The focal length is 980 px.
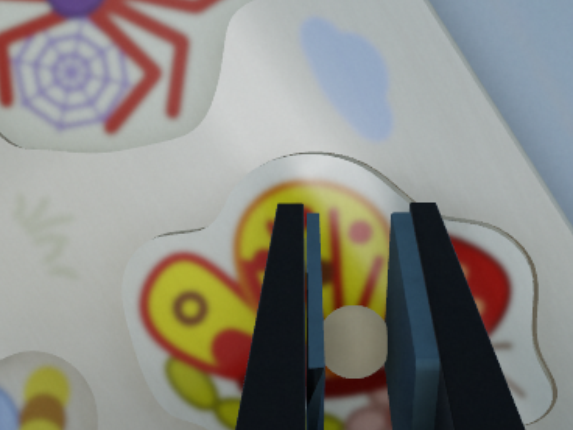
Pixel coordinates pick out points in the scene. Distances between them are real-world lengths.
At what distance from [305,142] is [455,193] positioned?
0.028 m

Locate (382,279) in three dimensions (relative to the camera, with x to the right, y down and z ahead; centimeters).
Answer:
(1.7, 1.1, 16.8)

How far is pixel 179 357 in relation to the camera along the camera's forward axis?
0.169m

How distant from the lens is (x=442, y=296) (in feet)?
0.429

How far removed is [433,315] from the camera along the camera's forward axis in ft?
0.418

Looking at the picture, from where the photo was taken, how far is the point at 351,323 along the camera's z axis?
15.7 centimetres

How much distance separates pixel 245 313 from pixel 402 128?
42 millimetres

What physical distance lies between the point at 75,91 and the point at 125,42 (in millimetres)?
12

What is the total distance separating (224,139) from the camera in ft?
0.558

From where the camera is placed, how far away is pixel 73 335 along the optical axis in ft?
0.561

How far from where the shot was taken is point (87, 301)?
171 millimetres

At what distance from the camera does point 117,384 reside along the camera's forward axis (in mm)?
171

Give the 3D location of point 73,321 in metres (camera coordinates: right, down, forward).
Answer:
(-0.037, 0.019, 0.171)

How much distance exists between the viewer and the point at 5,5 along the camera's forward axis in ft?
0.567

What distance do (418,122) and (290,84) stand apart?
23 mm

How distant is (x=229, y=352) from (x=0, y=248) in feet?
0.144

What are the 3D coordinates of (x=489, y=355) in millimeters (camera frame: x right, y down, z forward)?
(25, 17, 120)

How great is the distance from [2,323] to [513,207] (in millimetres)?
91
